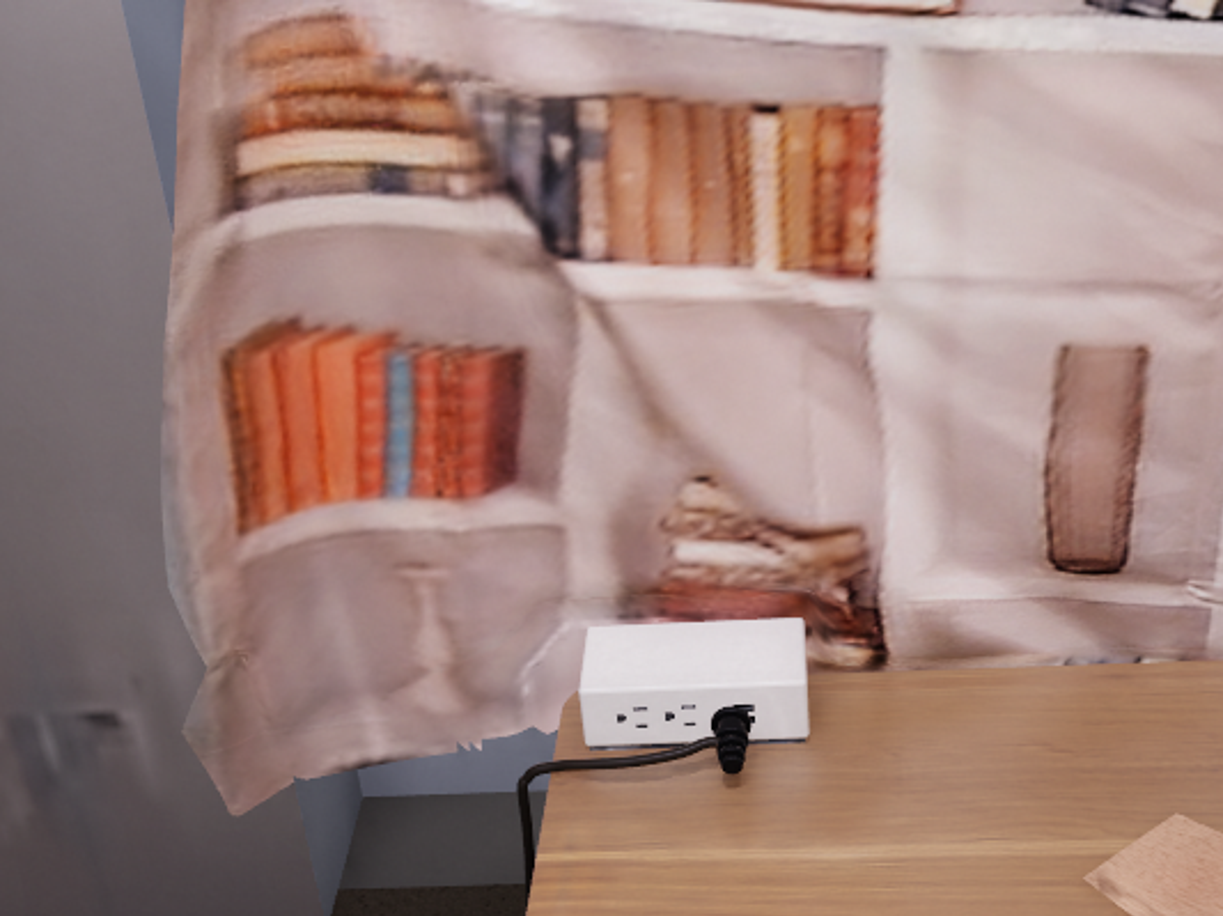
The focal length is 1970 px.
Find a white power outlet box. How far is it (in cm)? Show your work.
Location: (710, 666)
Endpoints: (578, 689), (807, 680)
Size in the image = sqrt((807 - 578)^2 + (689 - 680)^2) = 229 px
Real size: about 13.9 cm
Depth = focal length * real size / size in the image = 1970 * 13.9 / 229 = 119.6 cm
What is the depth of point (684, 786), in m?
1.188
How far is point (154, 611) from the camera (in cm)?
211.5
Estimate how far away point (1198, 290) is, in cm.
112.9
